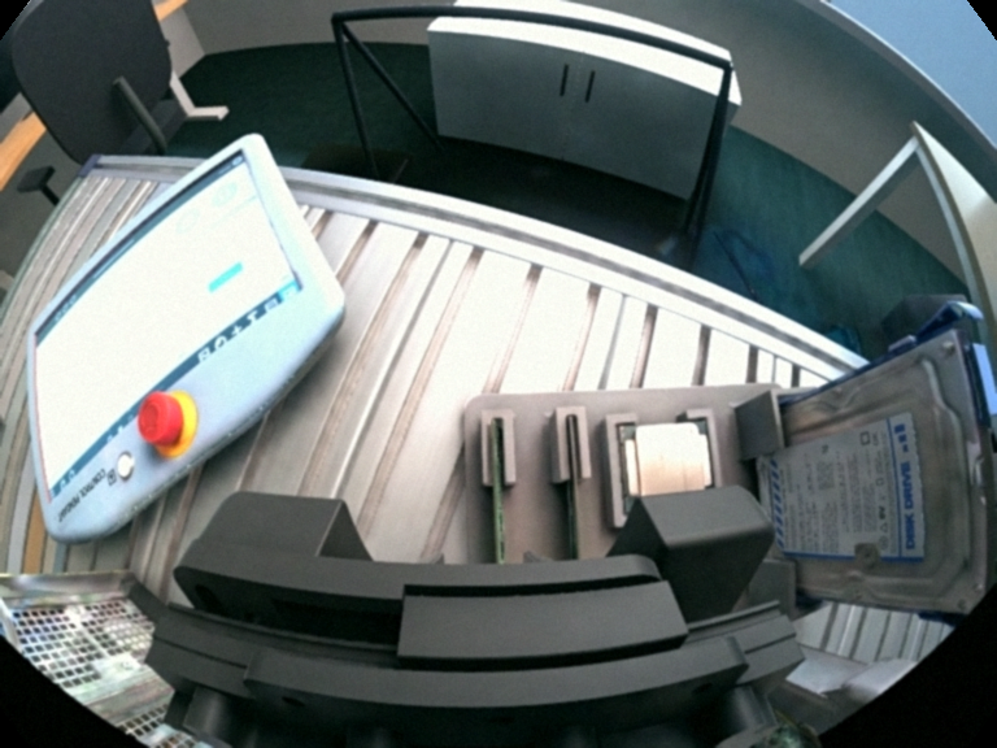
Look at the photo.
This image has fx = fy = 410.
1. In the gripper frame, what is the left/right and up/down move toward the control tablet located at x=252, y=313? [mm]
It's 130mm left and 77mm up.
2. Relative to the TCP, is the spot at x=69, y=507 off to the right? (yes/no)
no
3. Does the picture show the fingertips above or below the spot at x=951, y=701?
In the picture, the fingertips are above the spot at x=951, y=701.
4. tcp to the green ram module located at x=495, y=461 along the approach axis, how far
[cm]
4.2cm from the fingertips.
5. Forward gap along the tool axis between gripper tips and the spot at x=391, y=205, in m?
I'd say 0.212m.
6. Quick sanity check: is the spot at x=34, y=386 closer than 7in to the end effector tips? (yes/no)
no
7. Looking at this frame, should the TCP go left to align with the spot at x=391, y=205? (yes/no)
yes
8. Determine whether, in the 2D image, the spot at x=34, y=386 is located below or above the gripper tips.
In the 2D image, the spot at x=34, y=386 is above the gripper tips.
